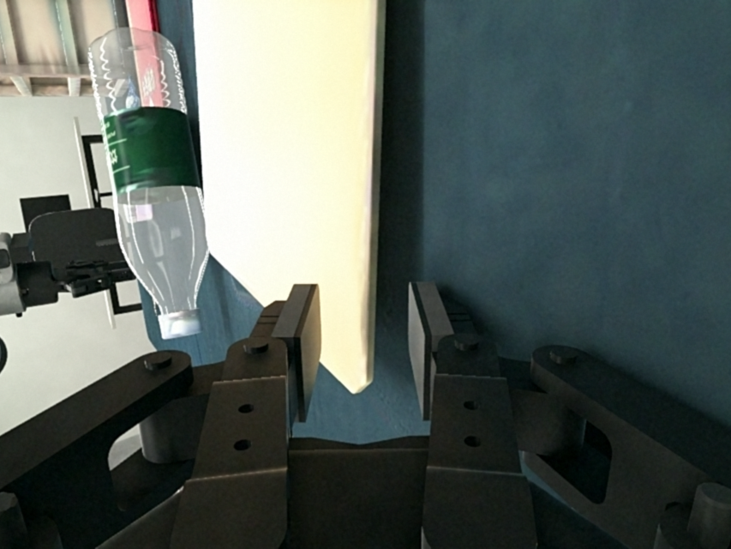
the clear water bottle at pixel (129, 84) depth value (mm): 395
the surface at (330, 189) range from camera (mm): 176
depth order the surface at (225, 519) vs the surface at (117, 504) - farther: surface at (117, 504)
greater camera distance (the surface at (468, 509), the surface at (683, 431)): surface at (683, 431)
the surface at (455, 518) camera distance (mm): 60
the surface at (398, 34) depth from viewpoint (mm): 156
